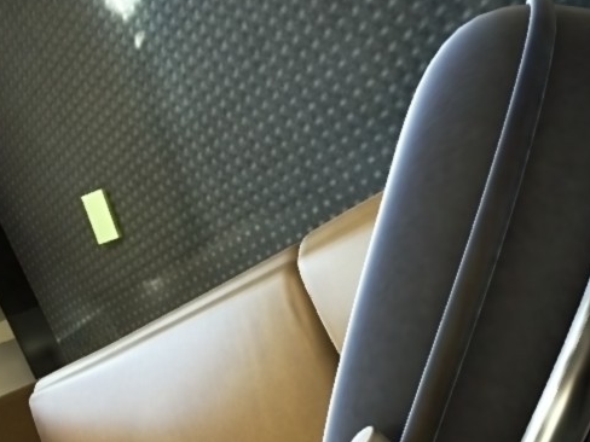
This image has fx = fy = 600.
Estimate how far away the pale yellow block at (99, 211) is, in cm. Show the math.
Actual size ≈ 11.5 cm
Edges: (92, 192), (110, 240)
Size in the image = sqrt((110 - 92)^2 + (240 - 192)^2) = 51 px
Distance from the camera = focal length * actual size / size in the image = 600 * 11.5 / 51 = 135.3 cm
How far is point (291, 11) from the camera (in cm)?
94.1
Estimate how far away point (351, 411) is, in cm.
11.3
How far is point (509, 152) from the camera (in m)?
0.10
